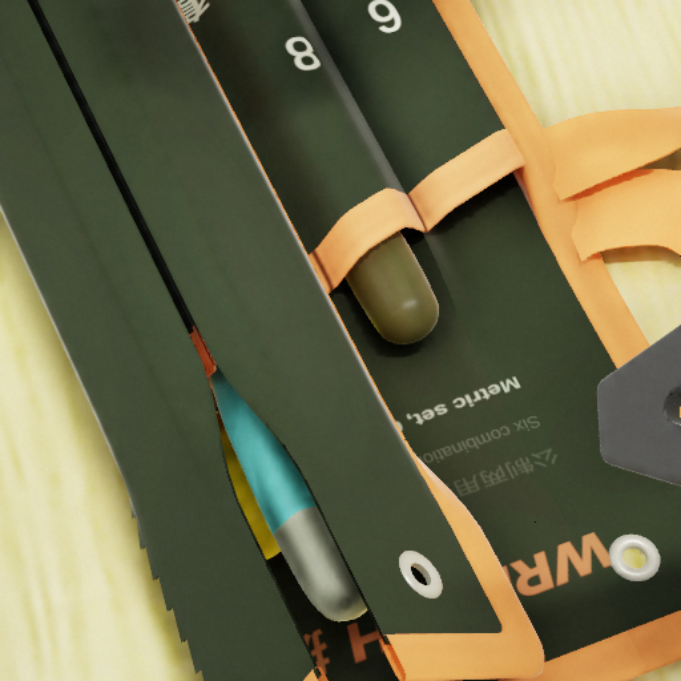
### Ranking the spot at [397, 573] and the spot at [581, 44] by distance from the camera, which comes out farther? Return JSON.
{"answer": "spot at [581, 44]"}

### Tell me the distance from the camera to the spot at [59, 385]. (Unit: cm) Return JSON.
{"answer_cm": 58.8}

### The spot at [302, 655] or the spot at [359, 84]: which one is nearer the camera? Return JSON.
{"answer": "spot at [302, 655]"}

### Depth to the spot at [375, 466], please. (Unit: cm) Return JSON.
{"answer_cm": 54.5}

